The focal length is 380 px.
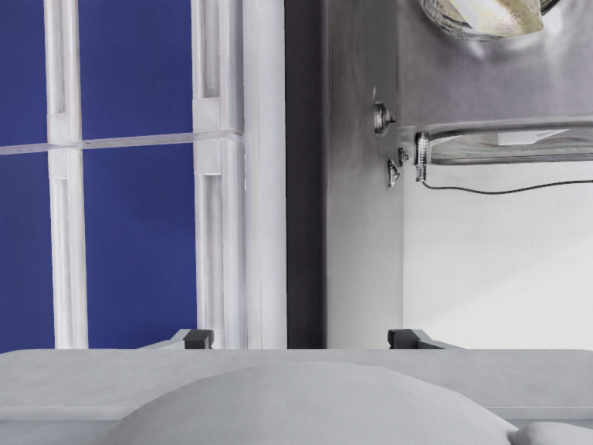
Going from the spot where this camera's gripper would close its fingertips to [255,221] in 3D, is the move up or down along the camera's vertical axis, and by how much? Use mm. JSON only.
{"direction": "up", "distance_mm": 57}

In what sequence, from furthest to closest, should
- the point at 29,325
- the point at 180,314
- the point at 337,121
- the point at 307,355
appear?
1. the point at 29,325
2. the point at 180,314
3. the point at 337,121
4. the point at 307,355

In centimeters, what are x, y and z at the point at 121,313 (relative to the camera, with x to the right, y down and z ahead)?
(-14.7, 7.6, 31.9)

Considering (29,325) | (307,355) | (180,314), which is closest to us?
(307,355)

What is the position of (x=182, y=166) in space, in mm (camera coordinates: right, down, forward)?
(-88, -43, 293)

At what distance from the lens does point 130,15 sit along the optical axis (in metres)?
0.304

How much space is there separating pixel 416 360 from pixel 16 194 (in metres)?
0.388

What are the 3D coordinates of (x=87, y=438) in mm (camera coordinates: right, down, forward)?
(-43, 45, 79)

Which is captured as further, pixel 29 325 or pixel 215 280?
pixel 29 325

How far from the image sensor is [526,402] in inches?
3.49

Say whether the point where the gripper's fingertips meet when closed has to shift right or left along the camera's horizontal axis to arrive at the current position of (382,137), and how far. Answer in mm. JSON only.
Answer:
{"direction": "right", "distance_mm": 113}

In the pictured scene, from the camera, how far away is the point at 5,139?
35.5cm

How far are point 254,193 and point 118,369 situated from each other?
20.0cm

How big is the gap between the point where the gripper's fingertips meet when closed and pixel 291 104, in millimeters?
143

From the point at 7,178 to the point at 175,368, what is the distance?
355mm

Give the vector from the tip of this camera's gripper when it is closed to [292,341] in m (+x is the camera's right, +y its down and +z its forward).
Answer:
(-0.005, 0.019, 0.068)

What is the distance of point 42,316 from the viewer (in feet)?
1.142

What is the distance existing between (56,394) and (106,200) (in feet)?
0.840

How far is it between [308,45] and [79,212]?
0.240m

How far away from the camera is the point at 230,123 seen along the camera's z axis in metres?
0.275

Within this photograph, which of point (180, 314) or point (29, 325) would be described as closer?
point (180, 314)

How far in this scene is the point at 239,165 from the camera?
0.946 ft

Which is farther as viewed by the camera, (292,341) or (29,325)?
(29,325)

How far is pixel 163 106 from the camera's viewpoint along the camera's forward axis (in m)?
0.297

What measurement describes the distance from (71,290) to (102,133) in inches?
5.41

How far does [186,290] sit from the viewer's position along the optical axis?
29.7 cm

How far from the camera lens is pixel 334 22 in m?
0.249
